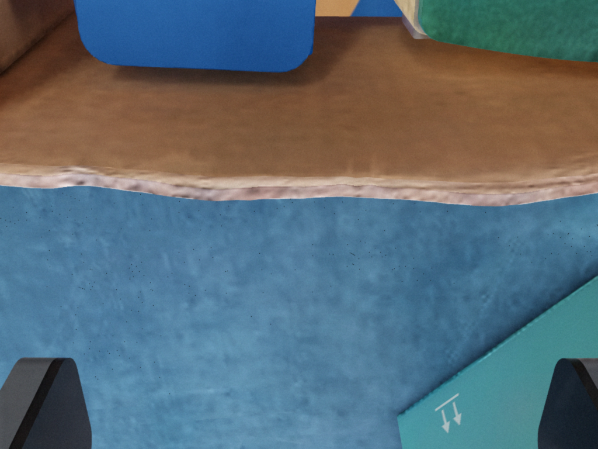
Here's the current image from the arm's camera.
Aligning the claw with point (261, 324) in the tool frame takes 2 cm to the left and 16 cm down.
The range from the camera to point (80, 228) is 33 cm.
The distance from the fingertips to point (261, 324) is 27 cm.
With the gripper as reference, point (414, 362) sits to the right.
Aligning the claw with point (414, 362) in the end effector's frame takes 7 cm to the right and 19 cm down.
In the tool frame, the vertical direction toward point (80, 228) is down.
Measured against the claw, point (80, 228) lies left.
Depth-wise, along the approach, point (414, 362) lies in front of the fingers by 22 cm.
